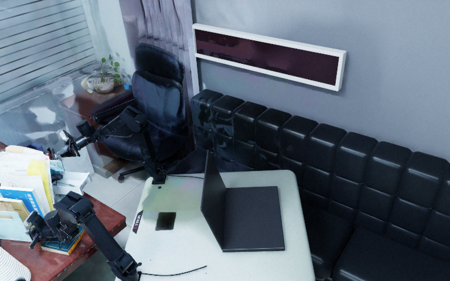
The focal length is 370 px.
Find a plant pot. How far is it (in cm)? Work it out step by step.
Location: (105, 87)
Edge pixels: (92, 90), (117, 71)
Apparent size = √((117 - 92)² + (90 - 71)²) = 31 px
Actual size ≈ 26.9 cm
Depth = focal length × actual size / apparent size = 370 × 26.9 / 31 = 321.1 cm
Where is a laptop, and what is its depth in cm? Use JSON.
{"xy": [254, 226], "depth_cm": 161.6}
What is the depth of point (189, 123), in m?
2.89
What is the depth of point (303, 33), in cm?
203.8
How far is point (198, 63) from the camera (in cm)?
262.5
